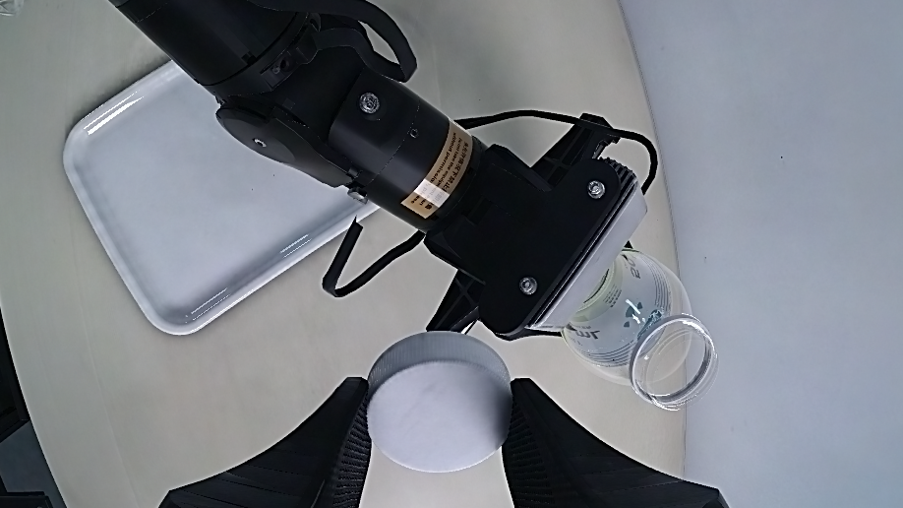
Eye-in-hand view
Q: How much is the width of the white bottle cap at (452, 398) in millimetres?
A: 37 mm.
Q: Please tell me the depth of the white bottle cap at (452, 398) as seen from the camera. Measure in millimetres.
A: 106 mm.
